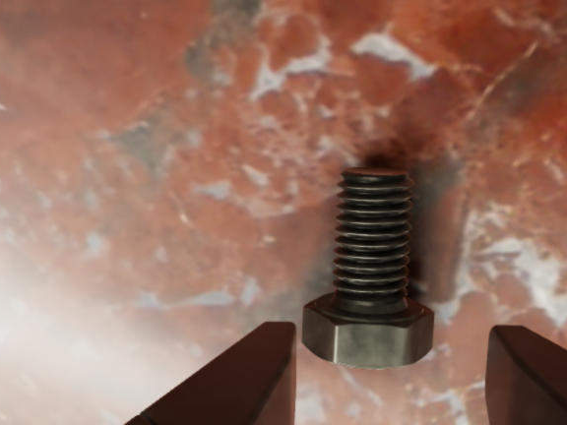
### how much further does the gripper need to advance to be level with the black bolt
Use centimeters.
3.2

### Forward gap along the gripper's pointing direction between gripper tips and the surface at 501,197? Use centimeters.
5.3

### alignment move for the surface at 501,197? Use centimeters. Positive means right and down.
+2.4, -0.6

